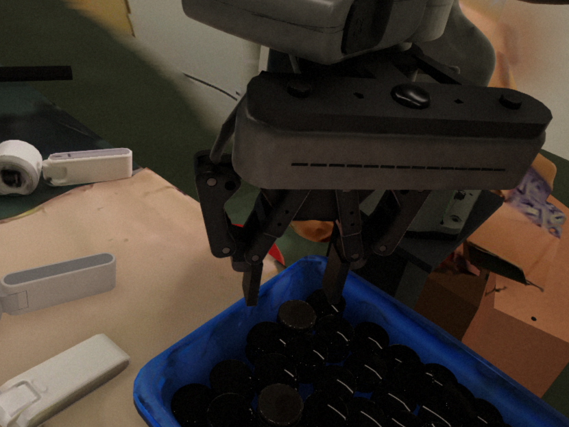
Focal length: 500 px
lens-to-spot at pixel (506, 215) distance: 153.7 centimetres.
depth to the grey handheld fan at (22, 290): 45.3 centimetres.
the white fan at (42, 404) observed depth: 37.1 centimetres.
the spot at pixel (201, 196)-to-spot at pixel (1, 390) depth gap: 10.7 centimetres.
more distant: the spot at pixel (4, 160) or the round cover at (272, 409): The spot at pixel (4, 160).
greater camera distance (the spot at pixel (348, 12), the spot at pixel (203, 181)): The spot at pixel (203, 181).
